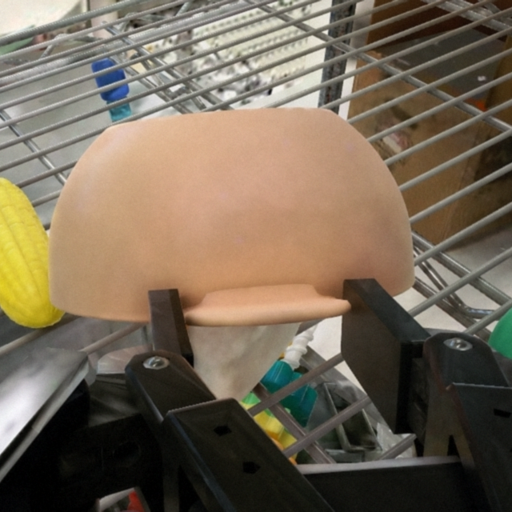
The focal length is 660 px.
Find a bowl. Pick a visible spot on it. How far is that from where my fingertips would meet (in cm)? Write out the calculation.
Where the fingertips would meet: at (258, 317), depth ≈ 17.0 cm
Bowl: at (287, 249), depth ≈ 16.6 cm
Forward = object depth - fingertip depth = 16.6 - 17.0 = -0.4 cm
Right of the fingertips ≈ 0.7 cm
Down from the fingertips ≈ -1.8 cm
Straight-line distance = sqrt(forward^2 + right^2 + down^2) = sqrt((-0.4)^2 + 0.7^2 + (-1.8)^2) = 2.0 cm
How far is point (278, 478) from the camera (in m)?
0.082
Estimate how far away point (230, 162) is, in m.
0.172
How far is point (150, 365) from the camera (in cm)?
12.0
